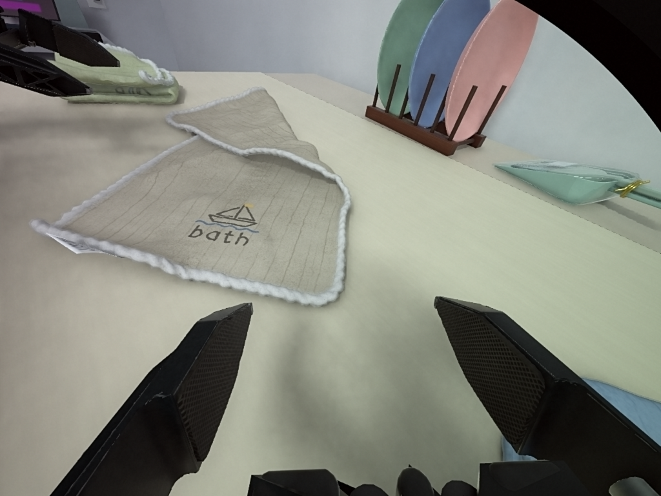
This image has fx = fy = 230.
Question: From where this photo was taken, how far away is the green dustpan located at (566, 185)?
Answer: 31.9 centimeters

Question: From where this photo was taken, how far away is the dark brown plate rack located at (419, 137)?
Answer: 42.8 centimeters

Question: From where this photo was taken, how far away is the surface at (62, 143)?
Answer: 27.1 centimeters

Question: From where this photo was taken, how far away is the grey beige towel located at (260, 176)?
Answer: 26.2 centimeters

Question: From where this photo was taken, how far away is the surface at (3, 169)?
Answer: 22.4 centimeters

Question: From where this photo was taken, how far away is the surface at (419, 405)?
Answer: 12.7 centimeters

